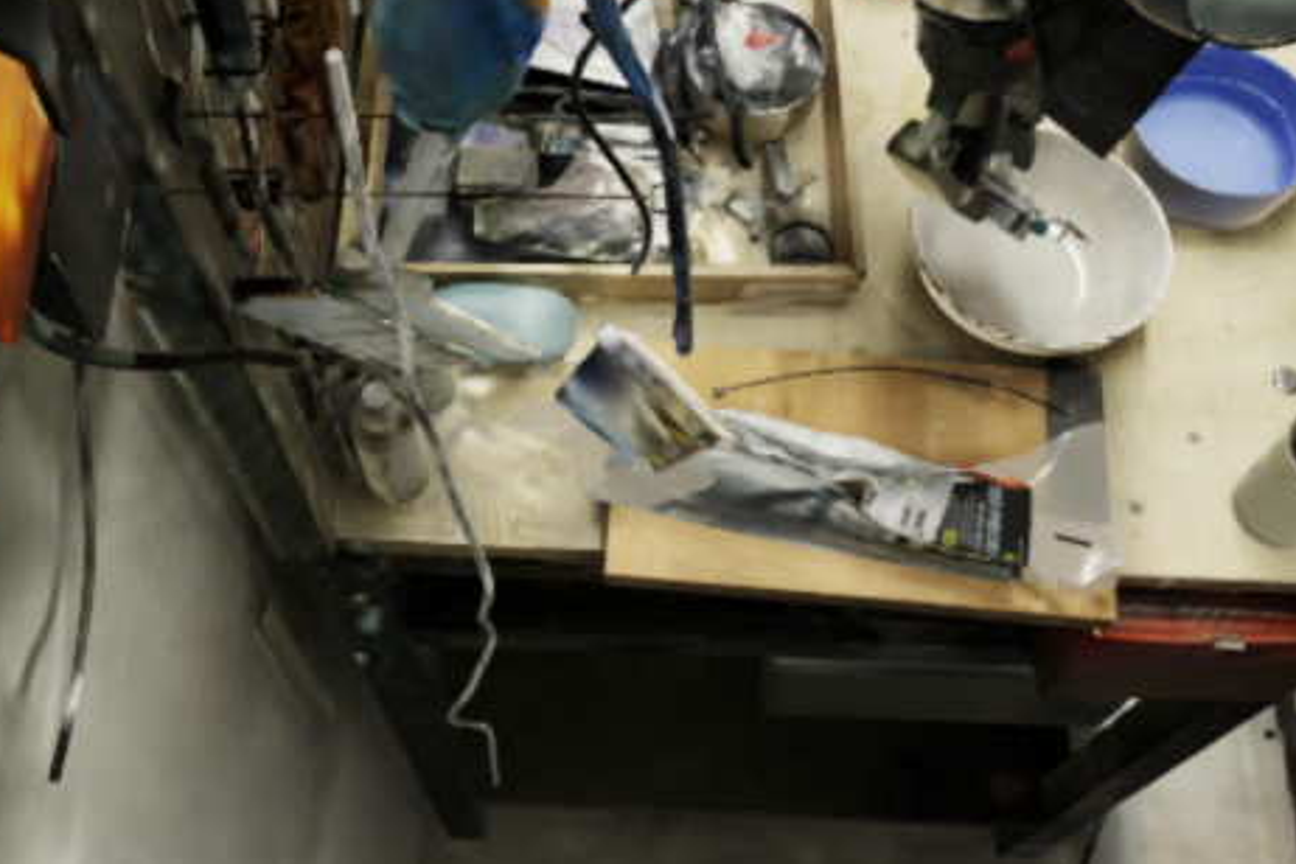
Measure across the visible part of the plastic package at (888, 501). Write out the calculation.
Physical size ≈ 27.7 cm
Edges: (575, 490), (1116, 510)
Size in the image = sqrt((1116 - 575)^2 + (510 - 490)^2) = 541 px
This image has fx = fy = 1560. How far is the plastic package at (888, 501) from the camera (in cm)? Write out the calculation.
Depth = focal length * physical size / size in the image = 1560 * 27.7 / 541 = 79.9 cm
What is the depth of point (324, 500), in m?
0.814
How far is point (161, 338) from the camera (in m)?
0.615
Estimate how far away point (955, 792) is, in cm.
145.6
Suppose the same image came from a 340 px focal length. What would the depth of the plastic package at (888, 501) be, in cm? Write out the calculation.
Depth = focal length * physical size / size in the image = 340 * 27.7 / 541 = 17.4 cm
